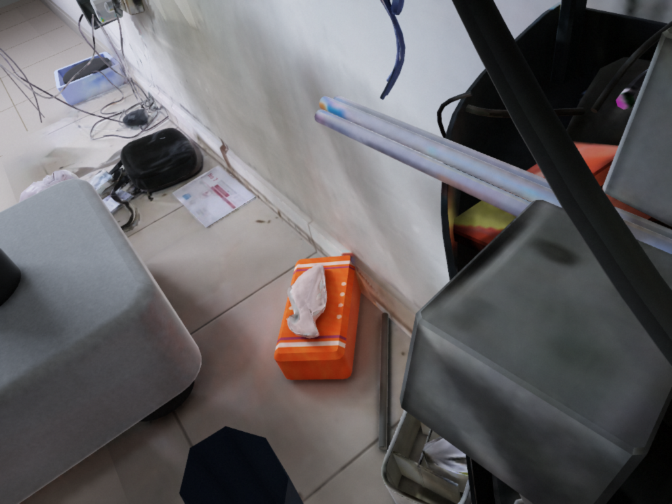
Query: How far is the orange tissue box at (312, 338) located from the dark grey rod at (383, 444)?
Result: About 19.6 cm.
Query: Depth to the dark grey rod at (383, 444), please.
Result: About 76.5 cm.
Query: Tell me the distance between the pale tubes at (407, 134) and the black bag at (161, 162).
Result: About 127.4 cm.
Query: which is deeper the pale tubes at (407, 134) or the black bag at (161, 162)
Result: The black bag.
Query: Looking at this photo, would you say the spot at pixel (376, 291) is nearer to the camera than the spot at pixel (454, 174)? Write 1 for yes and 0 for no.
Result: 0
